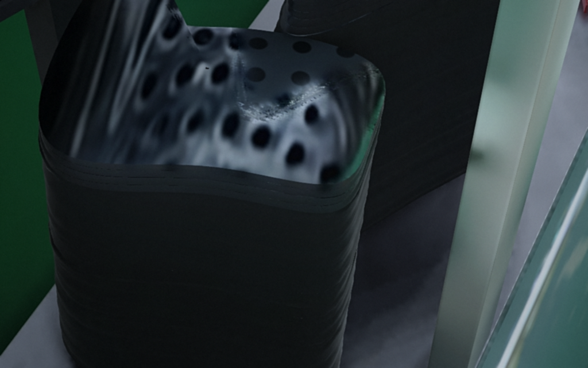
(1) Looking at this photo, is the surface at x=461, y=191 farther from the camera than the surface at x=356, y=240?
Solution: Yes.
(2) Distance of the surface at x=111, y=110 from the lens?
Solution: 51.2 centimetres.
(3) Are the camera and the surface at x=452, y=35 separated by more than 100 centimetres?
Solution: No.
